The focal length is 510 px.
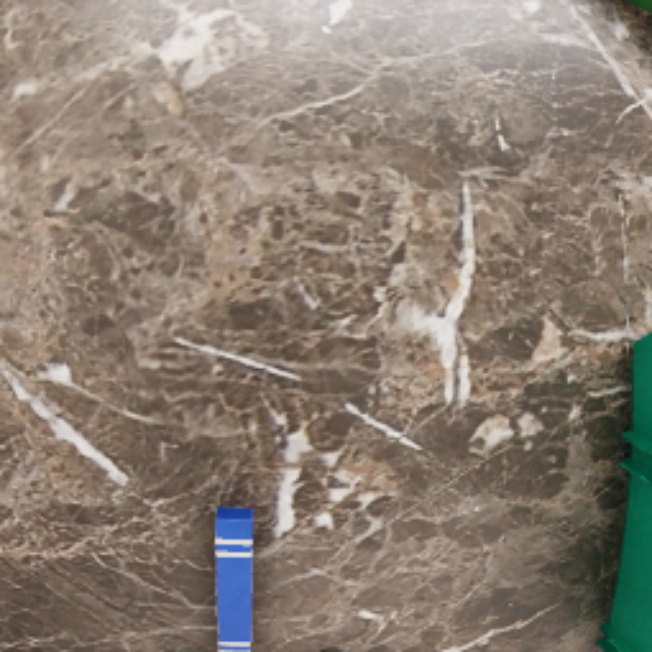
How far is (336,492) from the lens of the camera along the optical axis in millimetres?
161

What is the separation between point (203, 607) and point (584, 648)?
185 mm

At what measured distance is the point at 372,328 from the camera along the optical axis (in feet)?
0.505

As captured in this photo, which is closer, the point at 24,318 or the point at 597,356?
the point at 24,318

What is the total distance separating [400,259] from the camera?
152 millimetres

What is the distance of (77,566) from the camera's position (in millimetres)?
154

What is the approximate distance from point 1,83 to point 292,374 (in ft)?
0.445

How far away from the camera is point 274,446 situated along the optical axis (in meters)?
0.156

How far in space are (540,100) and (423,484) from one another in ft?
0.447

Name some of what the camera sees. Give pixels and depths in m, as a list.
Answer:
- blue striped stick (239, 591): 0.153 m

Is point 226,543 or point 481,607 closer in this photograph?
point 226,543

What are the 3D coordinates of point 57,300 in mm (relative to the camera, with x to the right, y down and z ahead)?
(-82, -8, 140)

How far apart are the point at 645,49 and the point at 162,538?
25.9 centimetres

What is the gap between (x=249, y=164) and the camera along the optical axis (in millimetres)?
142

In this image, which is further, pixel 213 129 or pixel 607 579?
pixel 607 579

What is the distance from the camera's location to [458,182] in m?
0.151

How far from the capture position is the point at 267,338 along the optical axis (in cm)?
15.0

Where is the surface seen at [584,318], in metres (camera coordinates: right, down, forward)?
(0.092, -0.002, 0.164)
